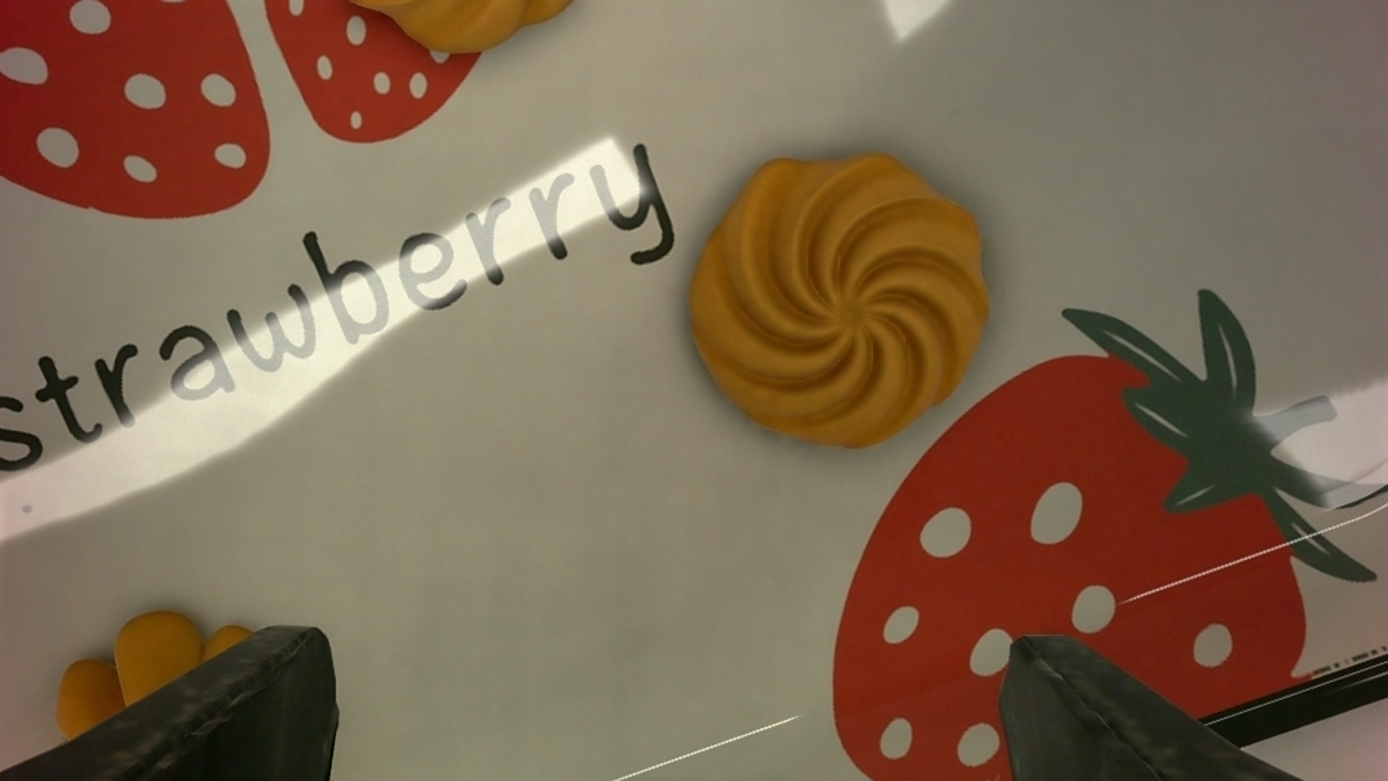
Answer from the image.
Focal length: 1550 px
The orange cookie seen at 808,345 is roughly 4.1 cm across.
The scene depth at the orange cookie seen at 808,345 is 21.2 cm.
